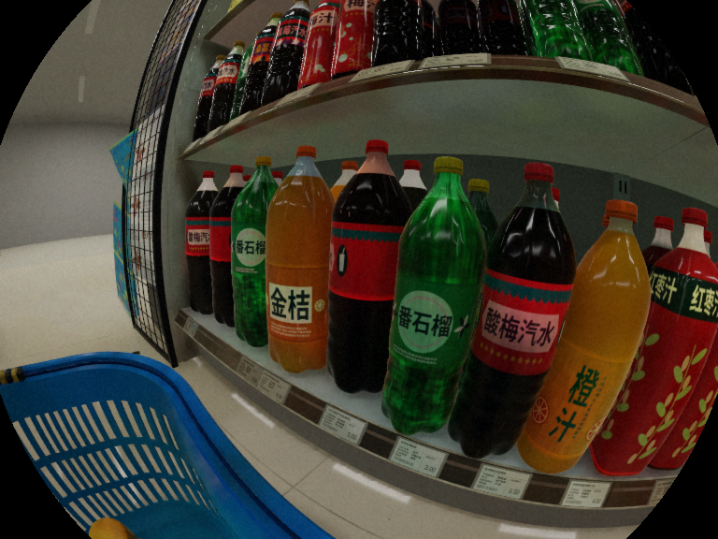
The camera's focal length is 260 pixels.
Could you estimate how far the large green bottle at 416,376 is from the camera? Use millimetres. Looks like 238 millimeters.
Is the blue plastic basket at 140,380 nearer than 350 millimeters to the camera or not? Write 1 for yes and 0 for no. 1
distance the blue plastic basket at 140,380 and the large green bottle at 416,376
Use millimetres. Approximately 271 millimeters.
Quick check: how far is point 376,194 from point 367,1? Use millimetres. Close to 280 millimeters.
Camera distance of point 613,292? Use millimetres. The depth is 136 millimeters.
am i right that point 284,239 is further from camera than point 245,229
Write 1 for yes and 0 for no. 0
